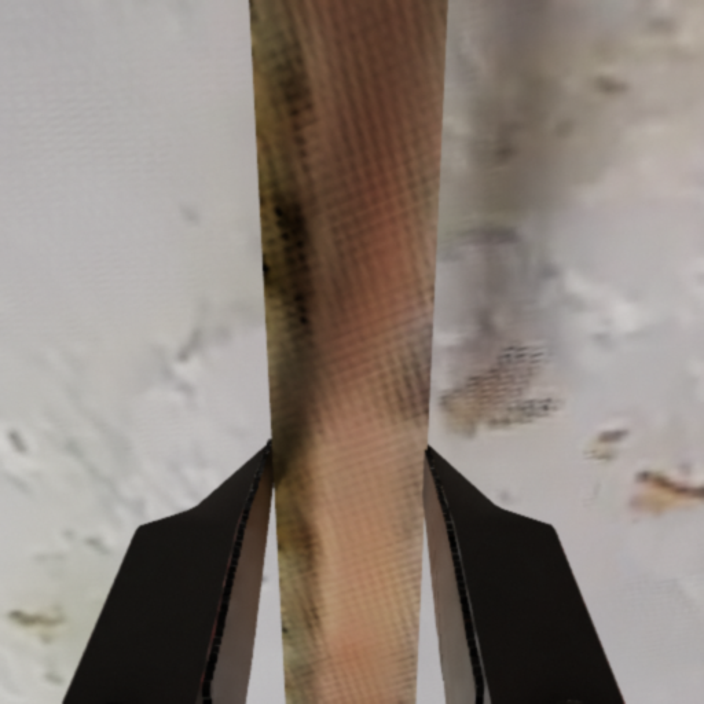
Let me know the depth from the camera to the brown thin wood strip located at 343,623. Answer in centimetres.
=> 13.1 cm
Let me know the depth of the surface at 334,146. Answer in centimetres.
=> 9.7 cm
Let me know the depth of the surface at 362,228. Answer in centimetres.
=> 10.1 cm
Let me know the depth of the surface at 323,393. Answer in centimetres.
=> 11.2 cm
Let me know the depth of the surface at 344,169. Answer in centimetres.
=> 9.8 cm
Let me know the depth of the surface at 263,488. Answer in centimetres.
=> 10.7 cm
